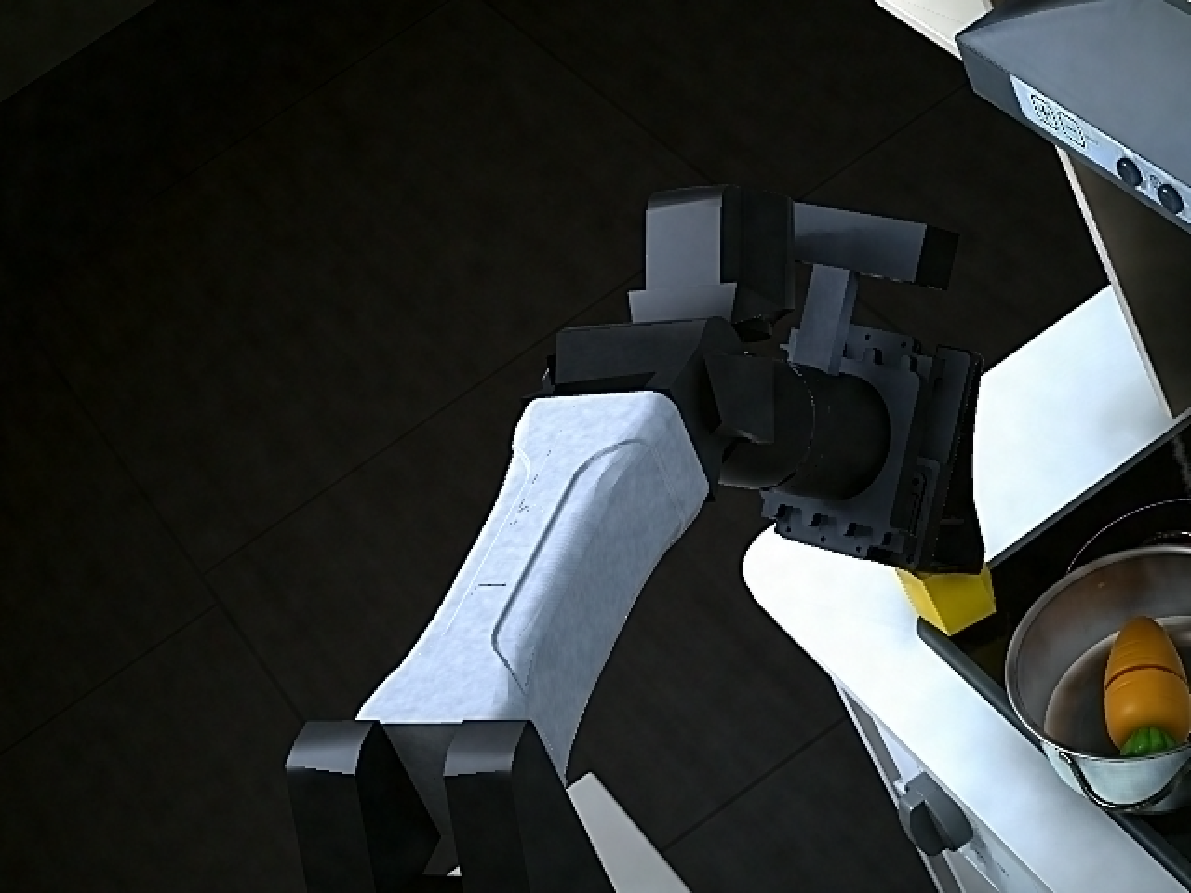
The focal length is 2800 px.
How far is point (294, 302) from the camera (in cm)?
275.3
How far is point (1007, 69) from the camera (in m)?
1.157
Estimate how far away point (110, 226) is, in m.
2.985
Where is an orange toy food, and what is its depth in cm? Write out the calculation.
Pixel: (1134, 646)
Edges: (1109, 658), (1175, 648)
Apparent span = sqrt((1175 - 1109)**2 + (658 - 648)**2) = 67 px
Actual span ~ 3.0 cm
Distance from the camera = focal length * actual span / apparent span = 2800 * 3.0 / 67 = 125.4 cm
